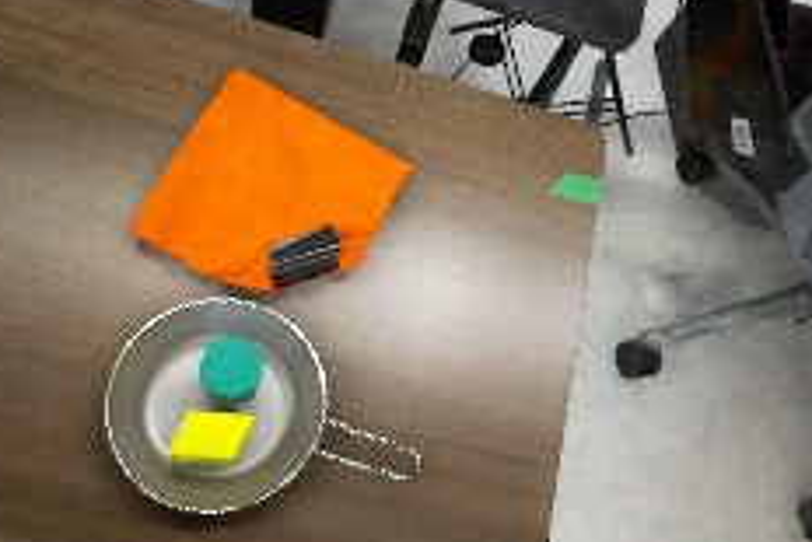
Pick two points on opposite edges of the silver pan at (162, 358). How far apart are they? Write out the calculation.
Physical span ≈ 12.8 cm
Opposite edges: (235, 301), (271, 496)
Span in pixels = √((271 - 235)² + (496 - 301)²) = 198 px
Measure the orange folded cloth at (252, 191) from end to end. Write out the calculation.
Physical span ≈ 14.9 cm
Opposite edges: (179, 150), (363, 254)
Span in pixels = √((363 - 179)² + (254 - 150)²) = 211 px
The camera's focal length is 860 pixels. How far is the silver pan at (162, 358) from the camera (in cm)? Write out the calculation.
Depth = focal length × physical span / span in pixels = 860 × 12.8 / 198 = 55.6 cm
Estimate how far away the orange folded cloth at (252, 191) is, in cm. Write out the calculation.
Depth = focal length × physical span / span in pixels = 860 × 14.9 / 211 = 60.7 cm
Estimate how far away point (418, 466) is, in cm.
55.8
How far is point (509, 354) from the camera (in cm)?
62.6
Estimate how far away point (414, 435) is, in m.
0.59
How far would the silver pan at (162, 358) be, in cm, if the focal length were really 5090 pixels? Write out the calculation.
Depth = focal length × physical span / span in pixels = 5090 × 12.8 / 198 = 329.1 cm
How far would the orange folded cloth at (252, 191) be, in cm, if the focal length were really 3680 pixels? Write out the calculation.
Depth = focal length × physical span / span in pixels = 3680 × 14.9 / 211 = 259.9 cm
